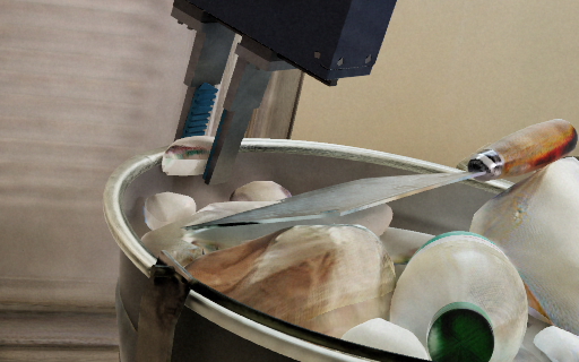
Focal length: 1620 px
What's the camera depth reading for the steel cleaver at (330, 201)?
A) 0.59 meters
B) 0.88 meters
B)
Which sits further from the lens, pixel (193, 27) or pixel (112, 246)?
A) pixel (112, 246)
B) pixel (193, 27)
A)
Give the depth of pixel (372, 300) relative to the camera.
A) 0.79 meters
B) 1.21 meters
A)
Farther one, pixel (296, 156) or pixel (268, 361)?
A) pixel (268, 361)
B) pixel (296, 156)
B)
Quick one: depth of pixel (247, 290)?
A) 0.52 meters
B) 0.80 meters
B)
